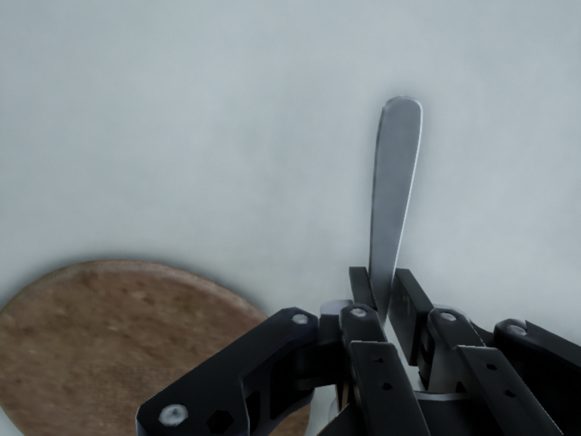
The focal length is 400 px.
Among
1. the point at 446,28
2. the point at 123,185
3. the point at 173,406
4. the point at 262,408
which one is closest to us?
the point at 173,406

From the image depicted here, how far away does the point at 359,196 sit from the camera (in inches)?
6.83

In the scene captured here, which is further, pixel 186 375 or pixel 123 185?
pixel 123 185

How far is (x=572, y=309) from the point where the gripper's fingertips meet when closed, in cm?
10.4

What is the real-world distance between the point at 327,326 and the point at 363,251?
0.066 meters

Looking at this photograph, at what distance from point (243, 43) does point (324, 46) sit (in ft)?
0.100

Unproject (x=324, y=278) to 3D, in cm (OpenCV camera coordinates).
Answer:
(1.7, 2.9, 19.3)

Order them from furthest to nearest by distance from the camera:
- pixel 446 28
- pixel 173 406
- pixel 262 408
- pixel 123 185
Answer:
1. pixel 123 185
2. pixel 446 28
3. pixel 262 408
4. pixel 173 406

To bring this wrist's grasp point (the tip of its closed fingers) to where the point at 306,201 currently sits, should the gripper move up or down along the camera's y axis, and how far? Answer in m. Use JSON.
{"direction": "up", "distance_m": 0.037}

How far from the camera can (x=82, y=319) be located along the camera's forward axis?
0.202 m

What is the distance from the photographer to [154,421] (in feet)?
0.261

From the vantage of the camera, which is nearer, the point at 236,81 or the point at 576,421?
the point at 576,421

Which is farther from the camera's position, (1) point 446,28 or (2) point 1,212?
(2) point 1,212

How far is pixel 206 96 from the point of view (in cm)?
15.8

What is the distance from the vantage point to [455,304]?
7.72 inches

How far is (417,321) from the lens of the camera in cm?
13.2

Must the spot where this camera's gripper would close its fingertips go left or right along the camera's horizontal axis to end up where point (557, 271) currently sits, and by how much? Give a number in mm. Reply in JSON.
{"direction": "right", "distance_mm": 87}

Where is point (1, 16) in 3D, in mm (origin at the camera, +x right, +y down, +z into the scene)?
(-108, -75, 149)

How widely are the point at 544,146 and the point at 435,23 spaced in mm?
66

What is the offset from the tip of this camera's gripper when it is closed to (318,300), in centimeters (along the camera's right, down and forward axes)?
(-2.2, 1.1, 3.0)

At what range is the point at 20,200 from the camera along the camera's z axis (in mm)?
184

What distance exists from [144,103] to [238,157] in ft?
0.140

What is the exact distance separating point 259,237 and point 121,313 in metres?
0.081

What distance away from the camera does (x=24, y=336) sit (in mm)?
209

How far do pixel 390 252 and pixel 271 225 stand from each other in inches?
2.19

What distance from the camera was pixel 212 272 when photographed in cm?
19.5

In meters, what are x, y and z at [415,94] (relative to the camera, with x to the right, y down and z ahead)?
(0.048, -0.047, 0.154)
